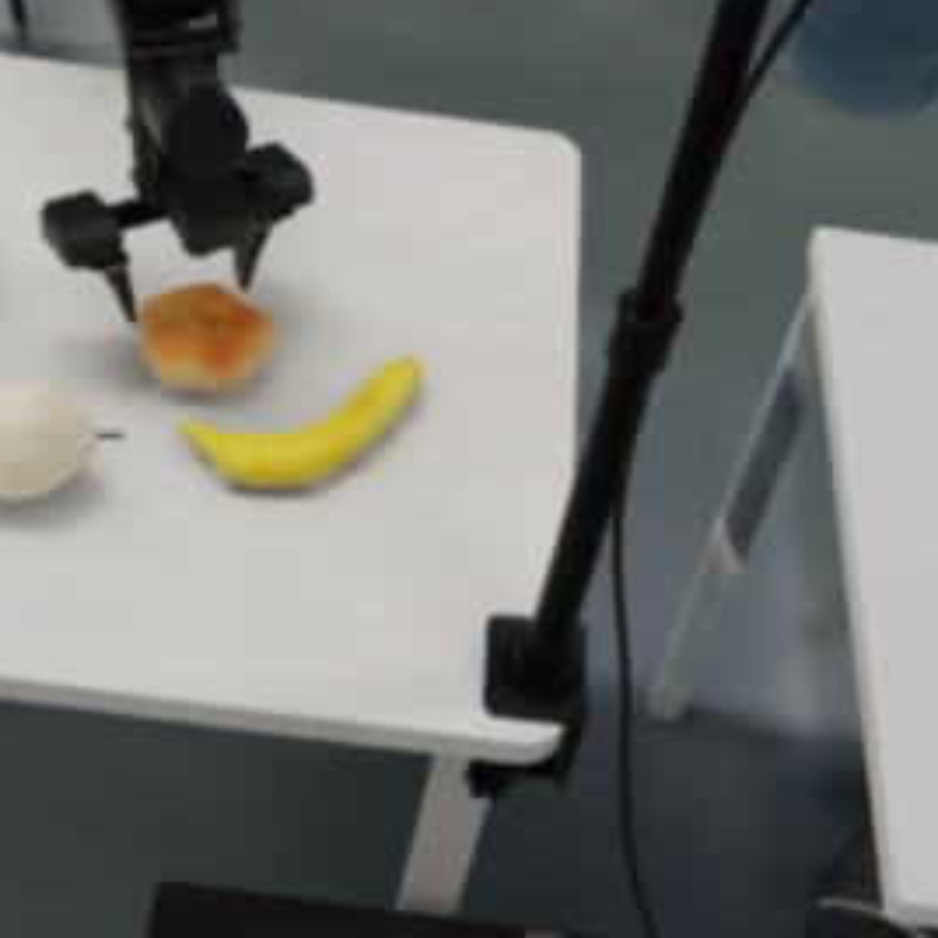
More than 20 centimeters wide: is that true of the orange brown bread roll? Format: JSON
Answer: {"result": false}
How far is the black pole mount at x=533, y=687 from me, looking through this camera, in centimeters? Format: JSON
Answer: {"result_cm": 113.1}
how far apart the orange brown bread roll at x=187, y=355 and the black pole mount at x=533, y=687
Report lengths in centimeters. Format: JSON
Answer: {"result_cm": 33.9}
